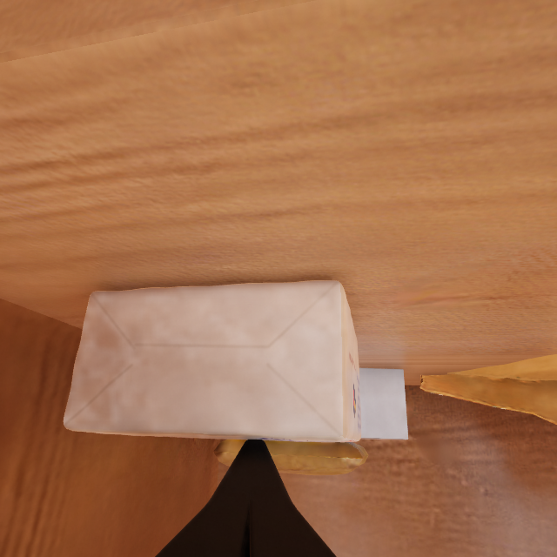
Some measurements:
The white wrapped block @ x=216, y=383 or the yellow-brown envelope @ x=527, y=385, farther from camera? The yellow-brown envelope
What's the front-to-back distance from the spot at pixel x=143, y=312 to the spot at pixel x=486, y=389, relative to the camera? Roughly 113 millimetres
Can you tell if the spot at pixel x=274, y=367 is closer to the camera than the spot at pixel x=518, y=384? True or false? True
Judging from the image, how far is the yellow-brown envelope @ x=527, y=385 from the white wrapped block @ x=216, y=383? Roughly 181 millimetres
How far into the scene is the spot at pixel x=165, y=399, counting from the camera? Roughly 100 millimetres
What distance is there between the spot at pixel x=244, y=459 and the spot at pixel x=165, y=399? Roughly 23 millimetres
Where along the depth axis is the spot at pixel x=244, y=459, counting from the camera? Roughly 93 millimetres
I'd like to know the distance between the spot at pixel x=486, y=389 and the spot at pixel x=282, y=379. Roughly 171 millimetres
